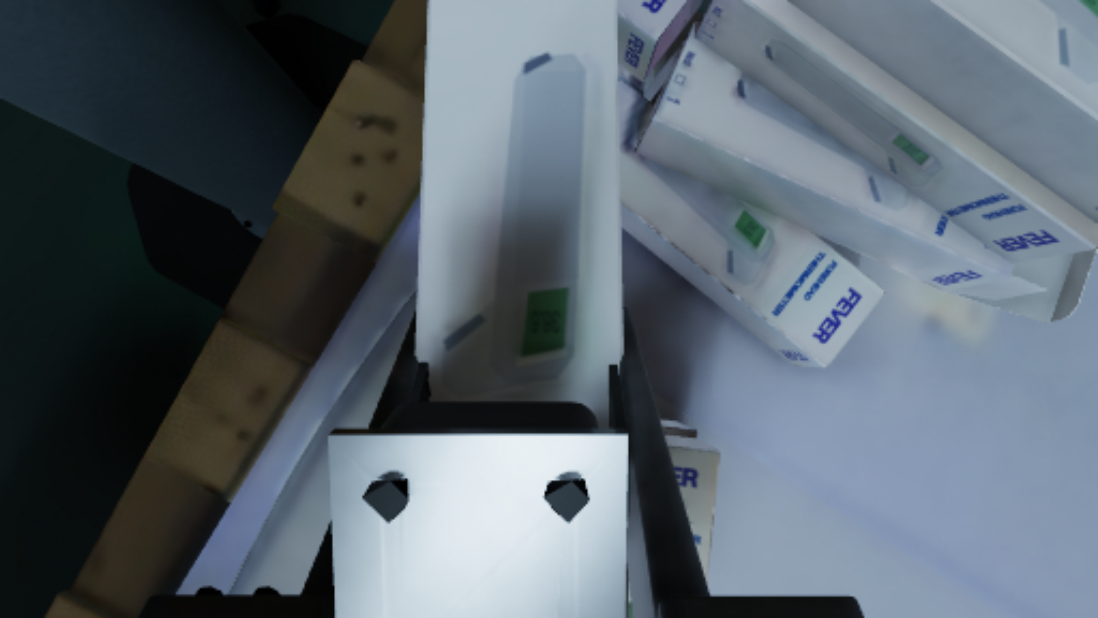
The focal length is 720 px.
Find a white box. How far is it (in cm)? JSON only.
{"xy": [747, 254], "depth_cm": 32.5}
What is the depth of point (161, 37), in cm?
53.2
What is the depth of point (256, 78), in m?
0.692
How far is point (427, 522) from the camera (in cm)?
6.6
